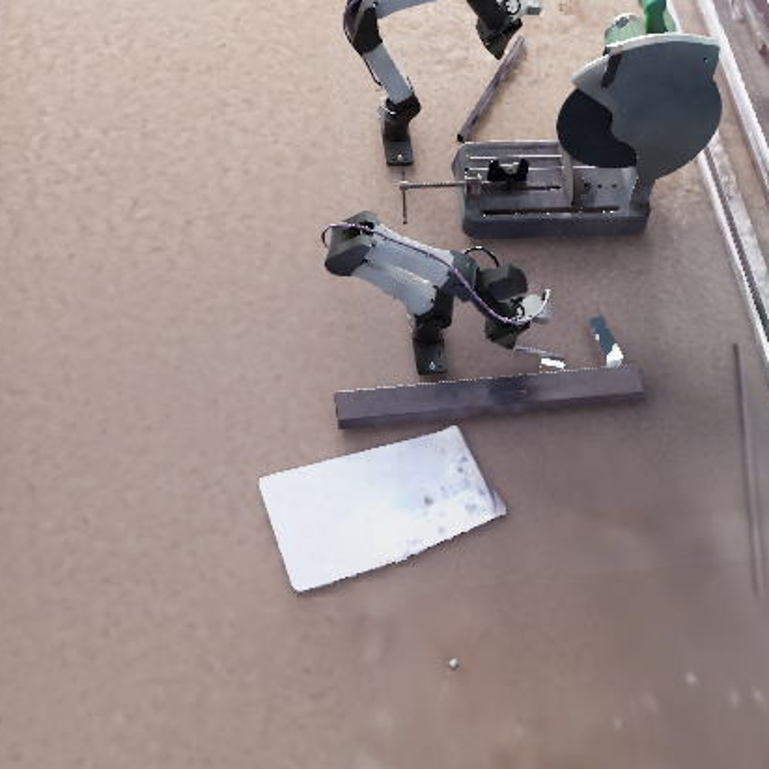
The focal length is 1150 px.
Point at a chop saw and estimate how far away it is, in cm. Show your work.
Position in the image: (624, 111)
Edge pixels: (472, 237), (718, 59)
Size in the image = √((718 - 472)² + (237 - 59)²) = 304 px
Physical size ≈ 68.8 cm
Distance from the camera = focal length × physical size / size in the image = 1150 × 68.8 / 304 = 260.3 cm
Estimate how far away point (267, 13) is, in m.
3.122
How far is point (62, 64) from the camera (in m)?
2.984
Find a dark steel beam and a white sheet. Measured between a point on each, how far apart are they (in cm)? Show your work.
Dark steel beam: pixel (497, 398), depth ≈ 250.4 cm
White sheet: pixel (372, 521), depth ≈ 237.4 cm
Difference in the image plane ≈ 37.1 cm
Depth difference = 250.4 - 237.4 = 13.0 cm
Total distance = √(difference in the image plane² + depth difference²) = √(37.1² + 13.0²) = 39.3 cm
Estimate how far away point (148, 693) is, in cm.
218.0
